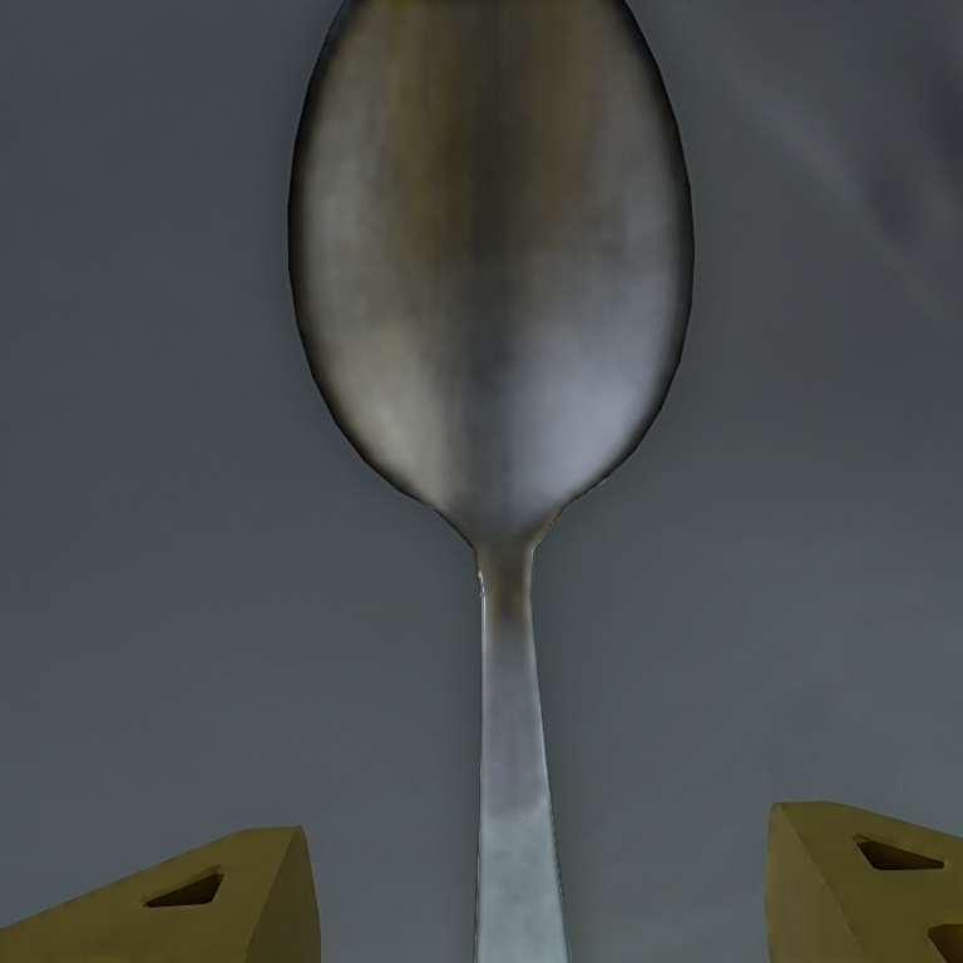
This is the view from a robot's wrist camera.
Estimate depth: the point at (151, 635). Give it in cm.
Answer: 14.0 centimeters.
Estimate depth: the point at (941, 692). Give it in cm.
Answer: 14.1 centimeters.
Estimate depth: the point at (143, 578). Give it in cm.
Answer: 13.8 centimeters.
Need to know: does aligning with the point at (151, 635) require a leftward move of the jaws?
Answer: Yes.
